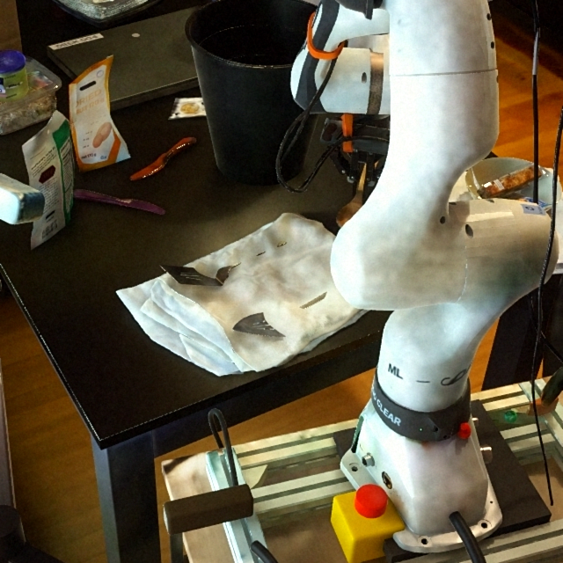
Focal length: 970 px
Question: depth of the white green pouch @ 57,186
In m, please. No need to be exact.
Answer: 1.6m.

Question: Find the distance between the clear plastic food container @ 25,113 and the camera. In m, please. No need to be exact.
Answer: 1.9m.

Question: Compare the depth of the orange utensil @ 180,147 and the point at 88,22; which is closer to the camera?
Answer: The orange utensil @ 180,147.

Question: Tell me if the white orange pouch @ 85,132 is nearer to the camera than 3m.
Answer: Yes.

Question: What distance is the green tub @ 18,86 from the camera at (m)? No need to be exact.
Answer: 1.8m.

Question: Looking at this photo, would you say the point at 244,524 is nearer to the camera than the point at 254,327?
Answer: Yes.

